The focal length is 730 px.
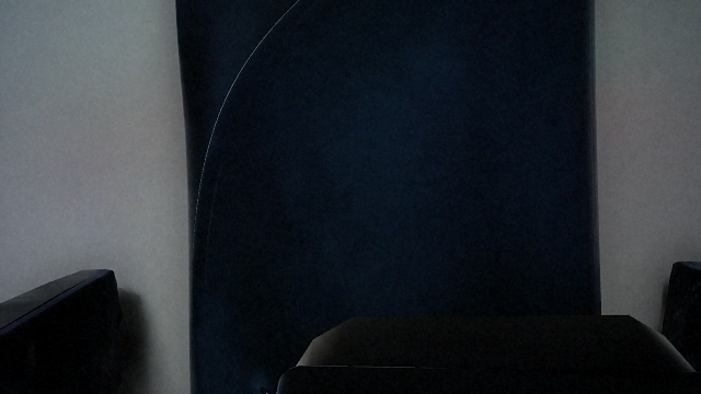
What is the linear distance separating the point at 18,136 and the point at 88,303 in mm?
44

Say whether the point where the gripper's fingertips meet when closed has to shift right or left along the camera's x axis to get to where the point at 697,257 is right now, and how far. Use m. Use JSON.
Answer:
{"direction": "right", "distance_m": 0.058}

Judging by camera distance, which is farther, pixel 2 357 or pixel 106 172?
pixel 106 172

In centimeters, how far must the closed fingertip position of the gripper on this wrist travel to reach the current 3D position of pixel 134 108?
6.2

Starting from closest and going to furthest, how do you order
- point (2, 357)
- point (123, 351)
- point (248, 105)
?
point (2, 357) → point (248, 105) → point (123, 351)

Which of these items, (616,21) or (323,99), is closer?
(323,99)

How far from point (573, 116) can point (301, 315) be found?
1.88 inches

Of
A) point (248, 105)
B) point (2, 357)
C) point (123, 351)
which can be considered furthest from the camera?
point (123, 351)

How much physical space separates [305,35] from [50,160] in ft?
0.202

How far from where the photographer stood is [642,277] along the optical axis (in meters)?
0.138

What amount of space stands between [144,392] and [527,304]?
78 mm

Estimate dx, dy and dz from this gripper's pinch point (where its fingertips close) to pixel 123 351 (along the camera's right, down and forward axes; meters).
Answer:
(-0.050, 0.009, 0.002)

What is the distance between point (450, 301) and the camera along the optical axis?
10.0cm

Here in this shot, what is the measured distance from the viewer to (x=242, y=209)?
0.361 ft

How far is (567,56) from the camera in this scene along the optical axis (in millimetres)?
102

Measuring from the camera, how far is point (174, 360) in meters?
0.139

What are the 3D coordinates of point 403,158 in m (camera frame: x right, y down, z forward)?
(0.007, -0.005, 0.101)

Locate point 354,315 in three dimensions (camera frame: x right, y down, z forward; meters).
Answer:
(0.001, 0.017, 0.102)

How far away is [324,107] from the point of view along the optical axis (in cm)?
10.5

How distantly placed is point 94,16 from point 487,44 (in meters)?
0.080

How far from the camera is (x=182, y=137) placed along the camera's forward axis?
0.458 ft

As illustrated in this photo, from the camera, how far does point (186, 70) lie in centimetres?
13.0

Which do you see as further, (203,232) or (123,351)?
(123,351)

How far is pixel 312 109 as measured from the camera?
0.106m

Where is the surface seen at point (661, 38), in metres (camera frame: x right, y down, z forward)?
(0.059, -0.030, 0.138)

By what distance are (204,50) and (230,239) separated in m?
0.037
